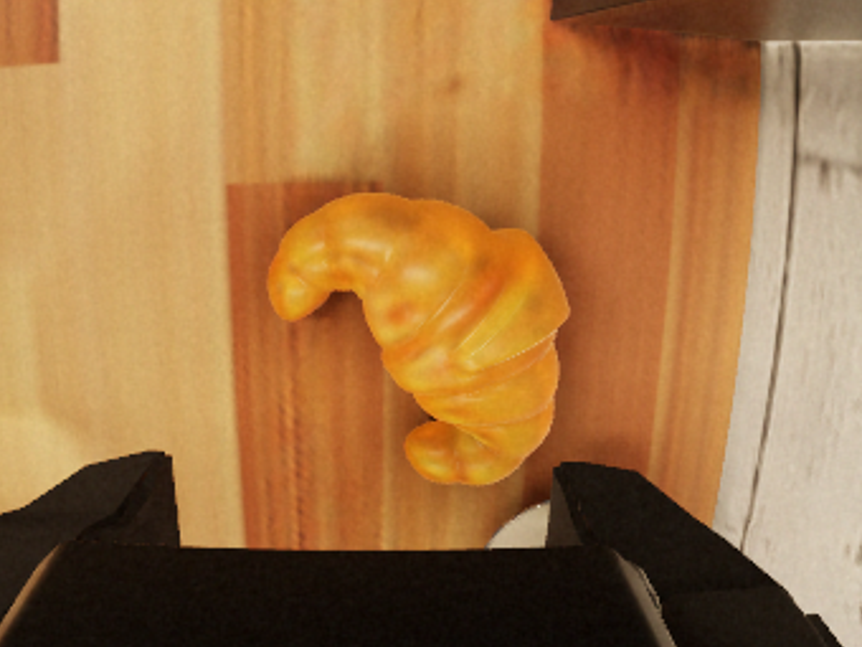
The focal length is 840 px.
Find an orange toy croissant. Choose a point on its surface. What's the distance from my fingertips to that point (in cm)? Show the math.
Where the fingertips would meet: at (358, 529), depth: about 10.6 cm
Orange toy croissant: at (508, 305), depth: about 13.4 cm
Ahead = object depth - fingertip depth = 13.4 - 10.6 = 2.8 cm
Right of the fingertips: about 2.4 cm
Down from the fingertips: about -2.9 cm
Total distance = sqrt(ahead^2 + right^2 + down^2) = sqrt(2.8^2 + 2.4^2 + (-2.9)^2) = 4.7 cm
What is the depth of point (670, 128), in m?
0.155
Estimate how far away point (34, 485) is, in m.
0.163
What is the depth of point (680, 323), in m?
0.167
